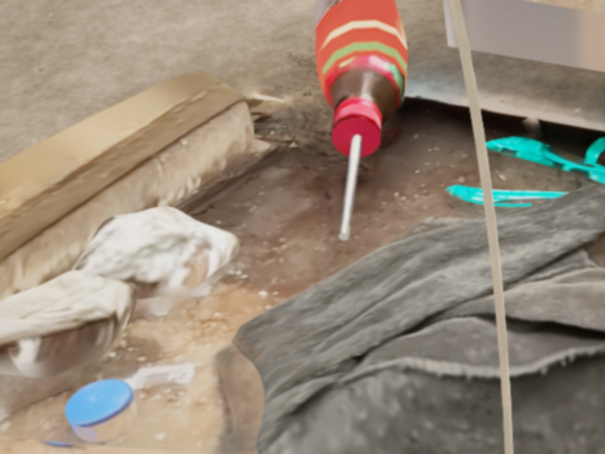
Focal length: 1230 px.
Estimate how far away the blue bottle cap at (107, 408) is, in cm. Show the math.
True span ≈ 3.0 cm
Edge pixels: (69, 421), (134, 399)
Span in the image = sqrt((134 - 69)^2 + (421 - 399)^2) = 69 px
Distance from the camera = focal length * true span / span in the image = 1230 * 3.0 / 69 = 53.5 cm
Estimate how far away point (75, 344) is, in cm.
57.6
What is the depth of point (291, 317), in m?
0.576
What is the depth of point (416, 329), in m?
0.515
